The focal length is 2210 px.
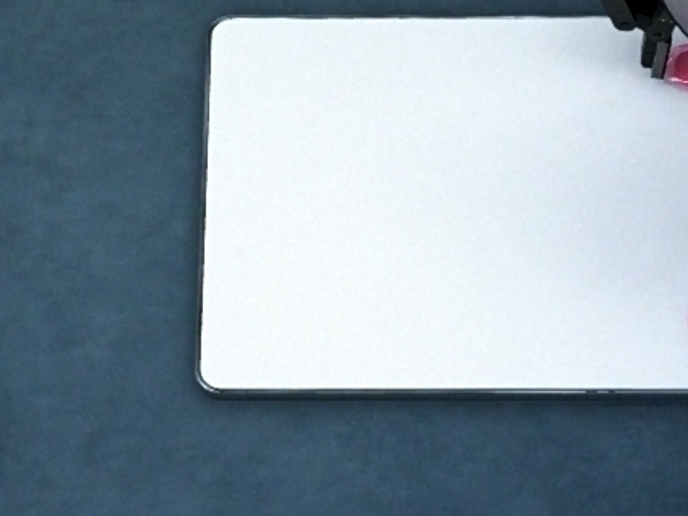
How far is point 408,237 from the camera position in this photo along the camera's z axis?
113.9 centimetres

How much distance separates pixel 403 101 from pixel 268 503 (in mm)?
237

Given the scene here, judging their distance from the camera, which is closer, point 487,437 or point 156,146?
point 487,437

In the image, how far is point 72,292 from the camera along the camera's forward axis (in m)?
1.131

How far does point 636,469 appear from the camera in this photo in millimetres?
1089

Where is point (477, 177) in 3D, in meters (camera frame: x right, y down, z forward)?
(0.070, -0.042, 1.157)

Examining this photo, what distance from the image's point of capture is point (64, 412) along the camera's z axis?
43.27 inches

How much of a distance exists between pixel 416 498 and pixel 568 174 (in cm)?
19.7

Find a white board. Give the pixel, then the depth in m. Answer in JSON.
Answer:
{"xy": [429, 137], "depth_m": 1.168}

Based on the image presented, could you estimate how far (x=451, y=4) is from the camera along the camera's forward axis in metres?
1.220

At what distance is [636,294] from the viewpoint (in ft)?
3.691

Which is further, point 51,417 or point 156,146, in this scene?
point 156,146

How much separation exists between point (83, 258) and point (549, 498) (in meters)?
0.269

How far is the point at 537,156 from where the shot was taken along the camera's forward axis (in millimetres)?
1163

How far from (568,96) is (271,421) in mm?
243

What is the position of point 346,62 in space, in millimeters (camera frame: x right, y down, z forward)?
(1, -106, 1190)

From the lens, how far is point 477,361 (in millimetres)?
1106
